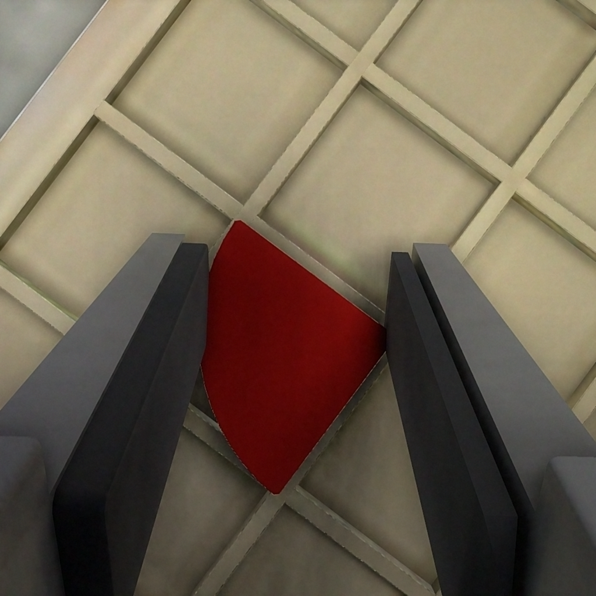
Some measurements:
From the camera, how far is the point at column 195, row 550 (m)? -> approx. 0.099m
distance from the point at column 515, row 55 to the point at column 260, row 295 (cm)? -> approx. 5.8cm
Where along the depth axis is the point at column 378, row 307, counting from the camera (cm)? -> approx. 9.7cm
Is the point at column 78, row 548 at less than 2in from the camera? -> yep
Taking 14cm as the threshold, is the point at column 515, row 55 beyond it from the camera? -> nope
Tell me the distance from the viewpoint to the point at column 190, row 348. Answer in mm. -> approx. 67mm
